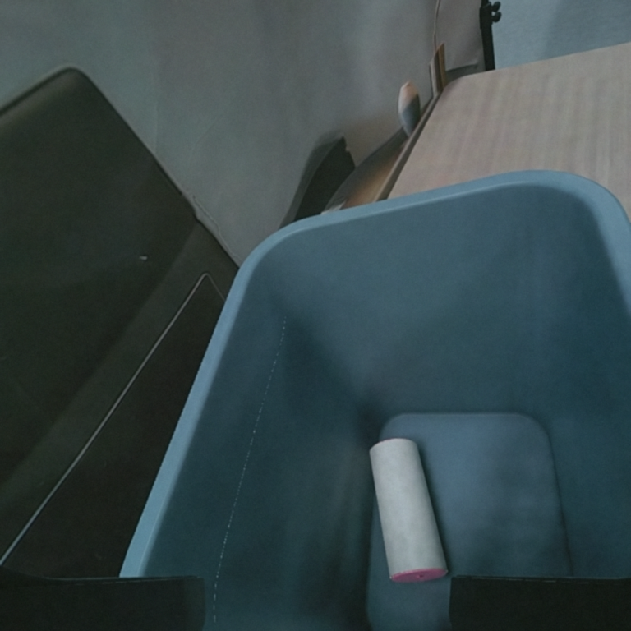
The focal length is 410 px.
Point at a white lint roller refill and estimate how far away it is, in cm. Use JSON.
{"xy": [402, 507], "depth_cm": 31.7}
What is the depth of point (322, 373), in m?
0.32
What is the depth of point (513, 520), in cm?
32.0
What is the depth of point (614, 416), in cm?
16.9
